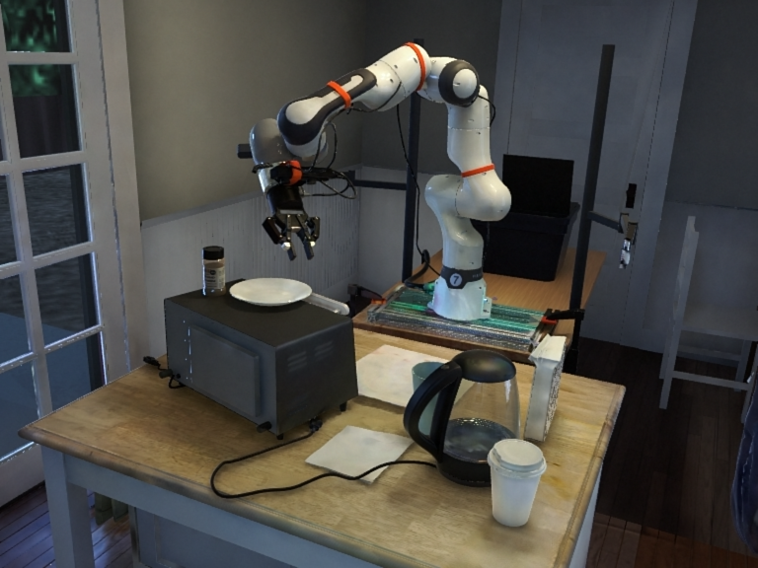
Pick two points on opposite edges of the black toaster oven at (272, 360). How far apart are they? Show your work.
Actual span ≈ 42.1 cm
Edge pixels: (165, 339), (357, 378)
Span in pixels = √((357 − 165)² + (378 − 339)²) = 196 px
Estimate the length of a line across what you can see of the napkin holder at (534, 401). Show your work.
Actual span ≈ 21.0 cm
Edge pixels: (526, 437), (550, 336)
Span in pixels = √((550 − 526)² + (437 − 336)²) = 104 px
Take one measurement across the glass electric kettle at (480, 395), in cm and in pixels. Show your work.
Actual span ≈ 22.2 cm
Edge pixels: (435, 461), (507, 357)
Span in pixels = √((507 − 435)² + (461 − 357)²) = 126 px
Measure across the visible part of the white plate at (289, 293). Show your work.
Actual span ≈ 17.0 cm
Edge pixels: (230, 291), (311, 291)
Span in pixels = 311 − 230 = 81 px
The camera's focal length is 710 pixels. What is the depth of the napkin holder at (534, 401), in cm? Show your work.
Distance = focal length × actual span ÷ span in pixels = 710 × 21.0 ÷ 104 = 143.4 cm
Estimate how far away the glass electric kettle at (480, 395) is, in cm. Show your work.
Distance = focal length × actual span ÷ span in pixels = 710 × 22.2 ÷ 126 = 125.1 cm
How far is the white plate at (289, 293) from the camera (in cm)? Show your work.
Distance = focal length × actual span ÷ span in pixels = 710 × 17.0 ÷ 81 = 149.0 cm
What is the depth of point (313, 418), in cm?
140.7
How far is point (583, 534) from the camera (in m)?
1.53
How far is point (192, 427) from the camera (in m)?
1.40
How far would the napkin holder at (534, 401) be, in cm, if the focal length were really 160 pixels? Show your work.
Distance = focal length × actual span ÷ span in pixels = 160 × 21.0 ÷ 104 = 32.3 cm
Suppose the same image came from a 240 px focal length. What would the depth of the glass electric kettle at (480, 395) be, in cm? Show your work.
Distance = focal length × actual span ÷ span in pixels = 240 × 22.2 ÷ 126 = 42.3 cm
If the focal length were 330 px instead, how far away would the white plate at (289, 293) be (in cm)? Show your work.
Distance = focal length × actual span ÷ span in pixels = 330 × 17.0 ÷ 81 = 69.3 cm
